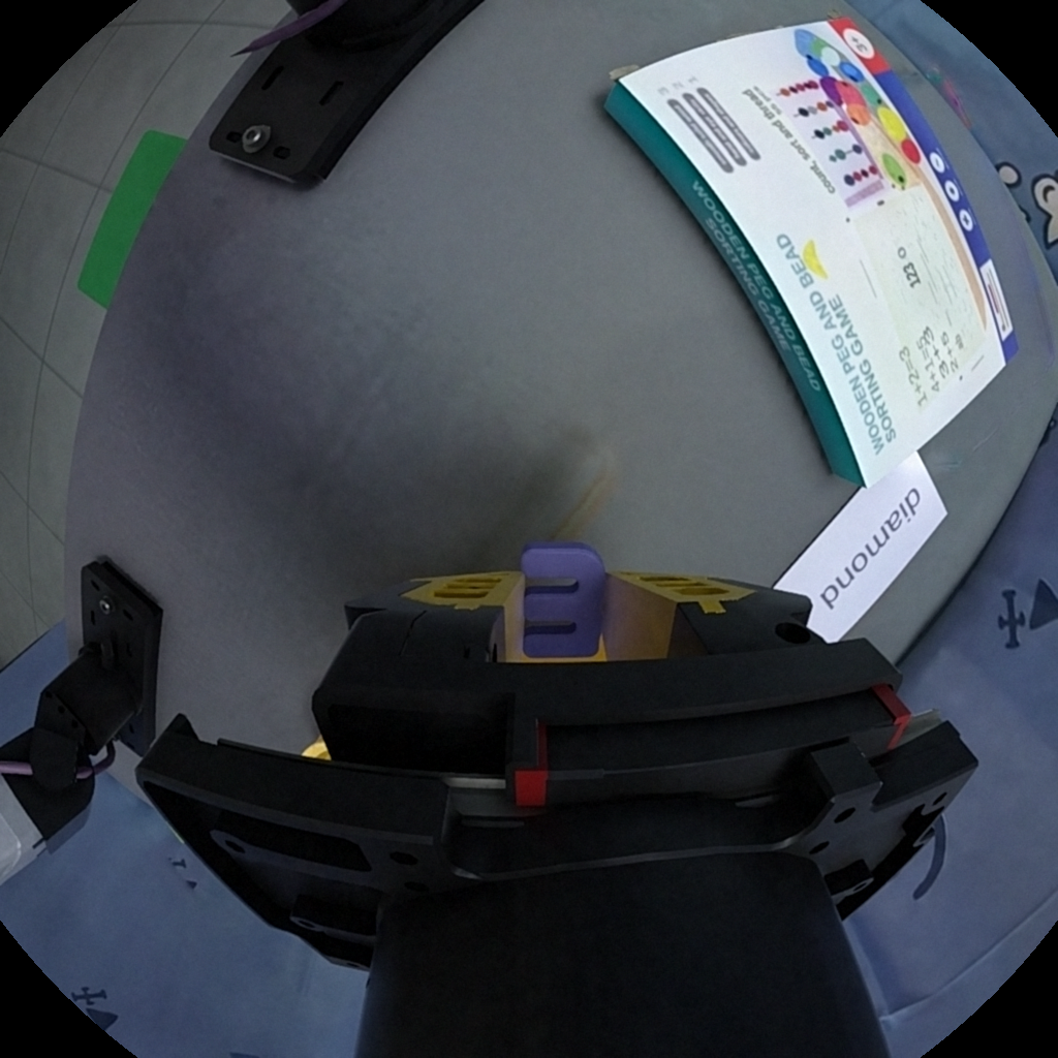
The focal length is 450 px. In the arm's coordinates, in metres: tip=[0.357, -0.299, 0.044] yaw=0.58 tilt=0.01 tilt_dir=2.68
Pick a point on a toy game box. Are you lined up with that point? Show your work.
Toy game box: pixel (859, 159)
Going straight down, the gripper lands at: (550, 505)
Offset right in the picture ≈ 0.138 m
Offset up in the picture ≈ 0.180 m
Picture right, in the arm's axes = (cos(yaw), sin(yaw)) = (cos(0.58), sin(0.58)) = (0.836, 0.548)
Picture up, in the arm's axes = (-sin(yaw), cos(yaw)) = (-0.548, 0.836)
Move = offset right · picture right + offset up · picture up = 0.138 · (0.836, 0.548) + 0.180 · (-0.548, 0.836) = (0.017, 0.226) m
Goal = tip + move = (0.357, -0.299) + (0.017, 0.226) = (0.374, -0.073) m
Distance to move = √(0.017² + 0.226²) = 0.227 m
Lined up (within 0.02 m)? 0.227 ≥ 0.02, so no
